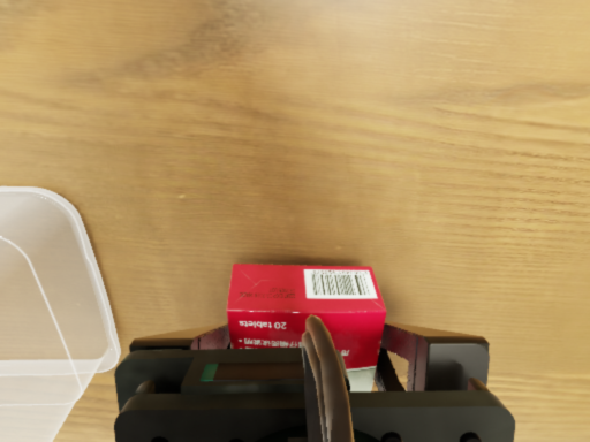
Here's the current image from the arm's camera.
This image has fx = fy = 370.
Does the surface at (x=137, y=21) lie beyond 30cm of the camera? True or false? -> False
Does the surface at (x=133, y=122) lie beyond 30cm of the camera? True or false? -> False
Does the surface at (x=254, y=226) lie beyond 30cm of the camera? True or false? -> False
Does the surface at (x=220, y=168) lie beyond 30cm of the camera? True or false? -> False
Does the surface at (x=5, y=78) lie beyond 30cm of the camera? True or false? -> False
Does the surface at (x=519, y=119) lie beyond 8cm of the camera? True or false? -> True
